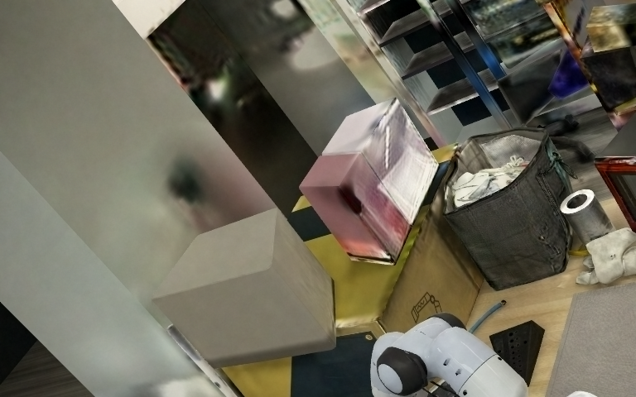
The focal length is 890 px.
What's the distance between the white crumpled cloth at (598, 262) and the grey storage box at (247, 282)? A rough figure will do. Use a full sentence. A string stretched from the white crumpled cloth at (598, 262) to the grey storage box at (247, 282) would measure 0.9m.
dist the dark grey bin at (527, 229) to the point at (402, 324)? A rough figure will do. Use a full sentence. The distance of the dark grey bin at (527, 229) from the point at (402, 324) is about 0.5m.
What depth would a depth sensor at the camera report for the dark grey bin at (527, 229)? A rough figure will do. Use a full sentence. Judging by eye, the dark grey bin at (527, 229) is 2.5m from the camera.
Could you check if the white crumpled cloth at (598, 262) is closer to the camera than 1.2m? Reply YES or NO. NO.
